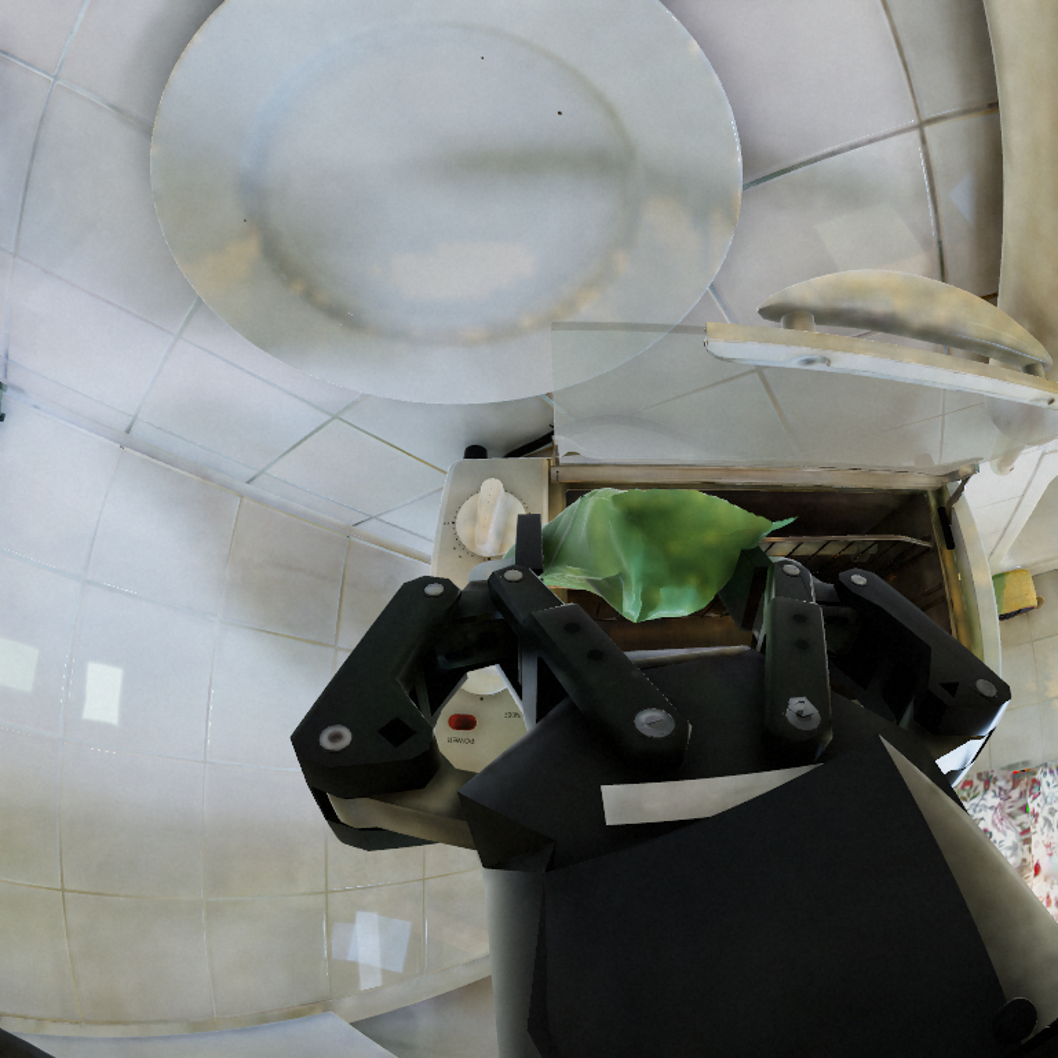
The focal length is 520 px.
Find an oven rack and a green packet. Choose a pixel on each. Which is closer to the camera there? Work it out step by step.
Oven rack: at (836, 537), depth ≈ 28.7 cm
Green packet: at (630, 555), depth ≈ 13.7 cm
Depths: 13.7 < 28.7
Closer: green packet
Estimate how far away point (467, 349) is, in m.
0.23
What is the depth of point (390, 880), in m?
0.40
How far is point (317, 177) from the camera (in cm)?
14.7
